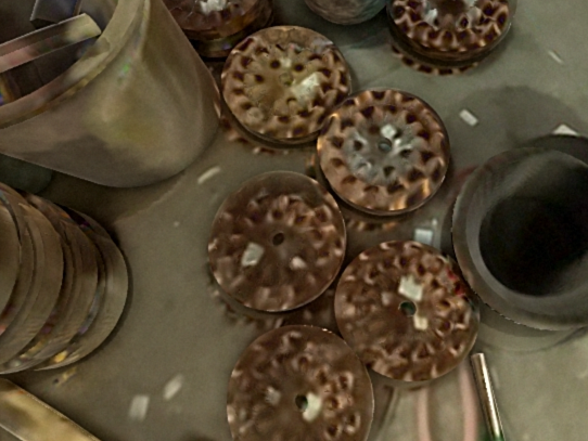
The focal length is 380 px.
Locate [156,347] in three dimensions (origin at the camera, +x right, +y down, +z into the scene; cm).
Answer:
(-11.2, 11.9, 38.8)

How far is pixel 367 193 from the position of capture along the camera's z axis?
345mm

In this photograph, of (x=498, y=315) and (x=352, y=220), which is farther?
(x=352, y=220)

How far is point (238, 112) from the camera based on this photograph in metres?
0.410

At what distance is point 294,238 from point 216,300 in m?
0.096

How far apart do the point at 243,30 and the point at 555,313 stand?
1.344 feet

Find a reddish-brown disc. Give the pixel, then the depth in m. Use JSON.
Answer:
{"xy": [284, 390], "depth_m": 0.321}

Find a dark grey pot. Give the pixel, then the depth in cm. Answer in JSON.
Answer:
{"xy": [577, 227], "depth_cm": 29.6}

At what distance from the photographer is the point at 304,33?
0.416 meters

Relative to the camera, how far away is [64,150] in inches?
13.36

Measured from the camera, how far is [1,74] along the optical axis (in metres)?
0.369

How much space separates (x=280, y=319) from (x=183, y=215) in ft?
0.468

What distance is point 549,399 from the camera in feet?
0.913

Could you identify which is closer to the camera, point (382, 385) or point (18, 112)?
point (18, 112)

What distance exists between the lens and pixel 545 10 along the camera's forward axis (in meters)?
0.384

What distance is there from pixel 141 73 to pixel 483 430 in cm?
39.1

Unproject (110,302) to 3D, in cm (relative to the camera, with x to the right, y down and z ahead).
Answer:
(-14.3, 7.4, 37.8)

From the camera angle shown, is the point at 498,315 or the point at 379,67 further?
the point at 379,67

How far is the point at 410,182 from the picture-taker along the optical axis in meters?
0.338
